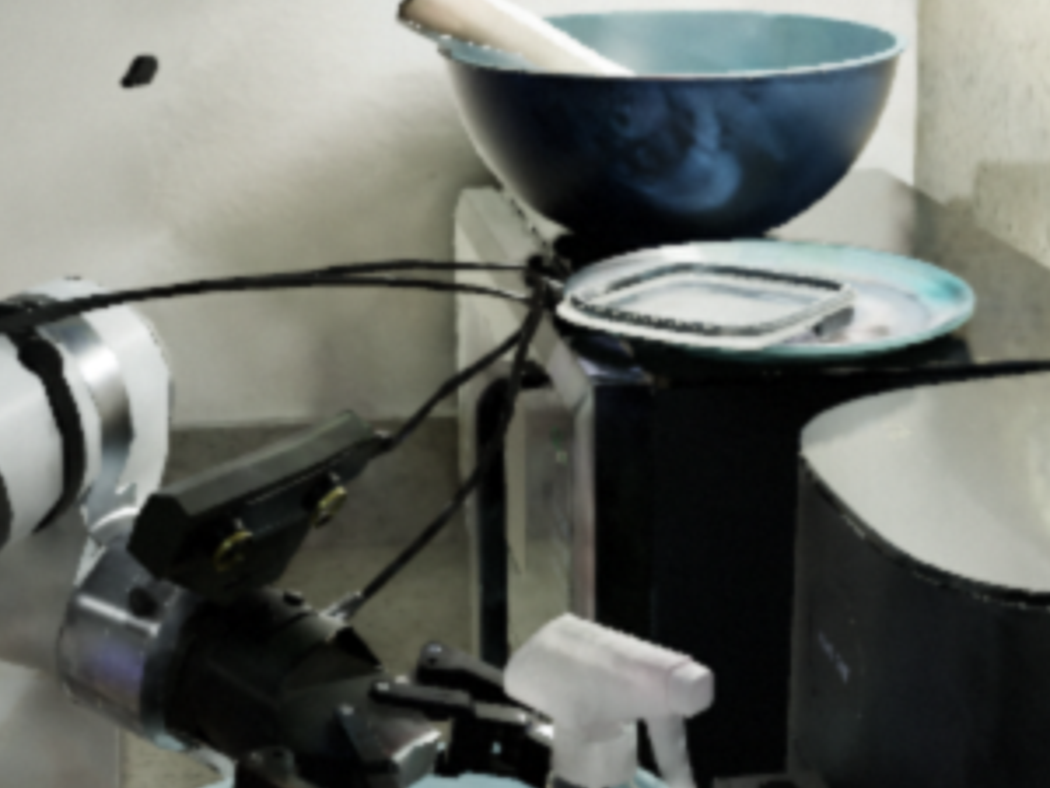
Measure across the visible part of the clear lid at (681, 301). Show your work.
Actual size ≈ 14.3 cm
Edge pixels: (581, 290), (853, 320)
Size in pixels = √((853 - 581)² + (320 - 290)²) = 274 px
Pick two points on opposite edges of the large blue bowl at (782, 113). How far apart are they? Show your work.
Actual size ≈ 24.9 cm
Edge pixels: (469, 135), (877, 119)
Size in pixels = √((877 - 469)² + (135 - 119)²) = 408 px
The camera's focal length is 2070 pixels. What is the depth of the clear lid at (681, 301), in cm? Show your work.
Depth = focal length × actual size / size in pixels = 2070 × 14.3 / 274 = 108.0 cm
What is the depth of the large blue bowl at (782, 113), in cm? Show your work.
Depth = focal length × actual size / size in pixels = 2070 × 24.9 / 408 = 126.3 cm
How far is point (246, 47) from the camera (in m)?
1.51
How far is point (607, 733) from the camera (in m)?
0.77
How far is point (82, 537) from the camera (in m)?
0.90
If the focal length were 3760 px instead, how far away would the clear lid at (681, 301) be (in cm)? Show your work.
Depth = focal length × actual size / size in pixels = 3760 × 14.3 / 274 = 196.2 cm
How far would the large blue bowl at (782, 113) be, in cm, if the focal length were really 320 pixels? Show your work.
Depth = focal length × actual size / size in pixels = 320 × 24.9 / 408 = 19.5 cm
